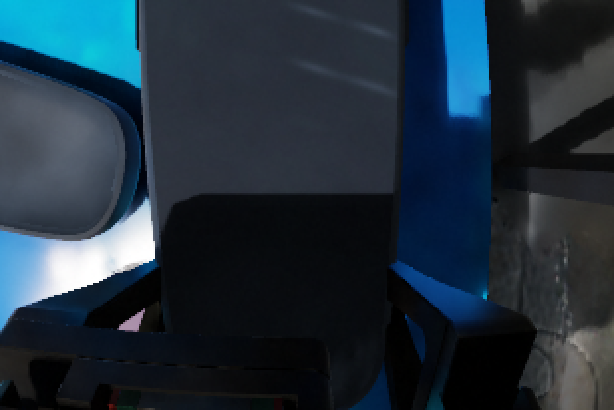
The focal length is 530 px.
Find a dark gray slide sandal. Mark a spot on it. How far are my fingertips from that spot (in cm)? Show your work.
Where the fingertips would meet: at (274, 273), depth ≈ 17.5 cm
Dark gray slide sandal: at (269, 253), depth ≈ 15.6 cm
Forward = object depth - fingertip depth = 15.6 - 17.5 = -1.9 cm
Right of the fingertips ≈ -0.1 cm
Down from the fingertips ≈ -1.0 cm
Distance = sqrt(forward^2 + right^2 + down^2) = sqrt((-1.9)^2 + (-0.1)^2 + (-1.0)^2) = 2.1 cm
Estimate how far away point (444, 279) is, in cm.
24.5
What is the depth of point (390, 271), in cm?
15.1
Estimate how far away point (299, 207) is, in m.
0.159
